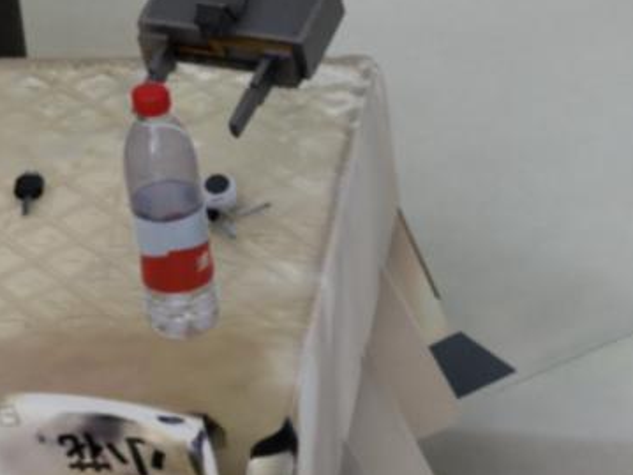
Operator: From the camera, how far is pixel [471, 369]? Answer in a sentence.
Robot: The estimated depth of pixel [471, 369] from the camera is 4.02 metres.
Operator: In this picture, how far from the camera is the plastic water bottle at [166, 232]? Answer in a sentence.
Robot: The range from the camera to the plastic water bottle at [166, 232] is 3.31 metres.
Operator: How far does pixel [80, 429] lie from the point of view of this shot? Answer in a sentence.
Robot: Pixel [80, 429] has a depth from the camera of 3.07 metres.
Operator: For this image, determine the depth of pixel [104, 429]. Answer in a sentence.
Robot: The image puts pixel [104, 429] at a depth of 3.08 metres.
